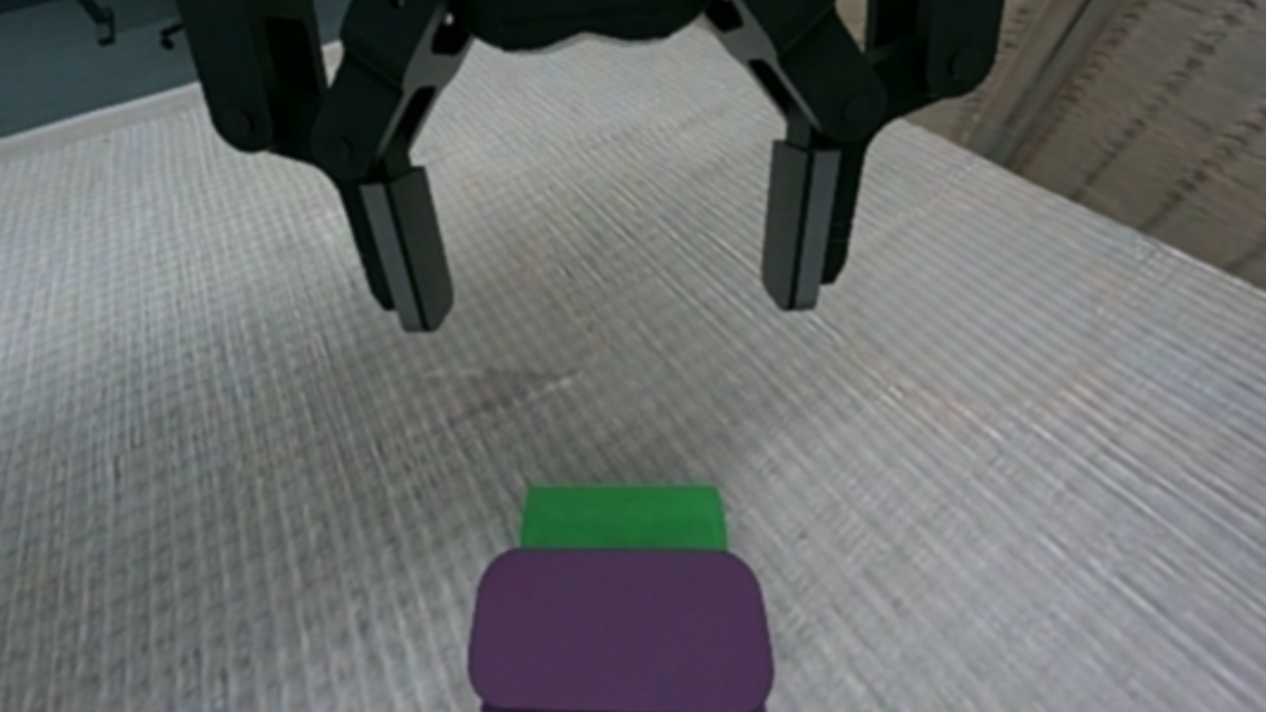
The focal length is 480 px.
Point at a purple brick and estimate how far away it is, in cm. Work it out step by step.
Location: (661, 620)
Edge pixels: (470, 636), (769, 636)
Size in pixels = 769 − 470 = 299 px
Physical size ≈ 6.0 cm
Distance = focal length × physical size / size in pixels = 480 × 6.0 / 299 = 9.6 cm
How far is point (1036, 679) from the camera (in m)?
0.145
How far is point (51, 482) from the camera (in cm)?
21.1
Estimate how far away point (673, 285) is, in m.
0.255
